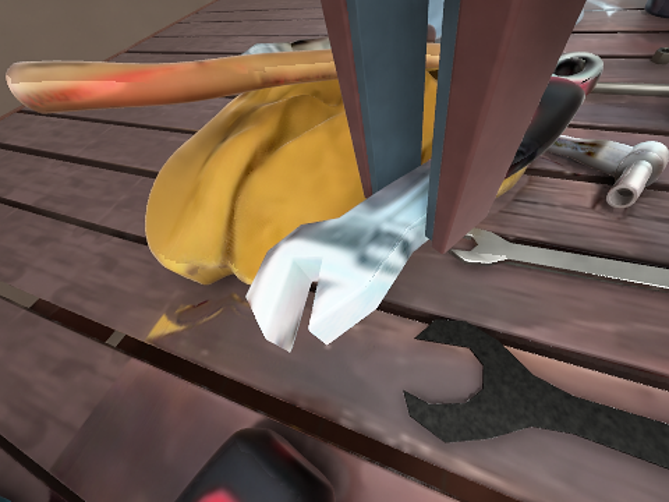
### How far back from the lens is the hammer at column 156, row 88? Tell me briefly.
Looks like 14.4 cm.

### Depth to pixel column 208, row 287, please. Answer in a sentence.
That's 20.6 cm.

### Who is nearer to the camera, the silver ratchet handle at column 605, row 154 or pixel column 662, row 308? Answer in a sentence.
The nearer one is pixel column 662, row 308.

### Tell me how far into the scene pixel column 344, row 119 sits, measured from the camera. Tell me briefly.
17.6 cm or so.

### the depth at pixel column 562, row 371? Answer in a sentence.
I'd estimate 12.4 cm.

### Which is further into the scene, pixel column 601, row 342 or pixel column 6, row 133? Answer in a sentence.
Pixel column 6, row 133, it's more distant.

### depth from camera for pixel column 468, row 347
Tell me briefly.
14.0 cm.

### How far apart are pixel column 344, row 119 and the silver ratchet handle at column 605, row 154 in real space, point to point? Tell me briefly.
18.4 cm or so.

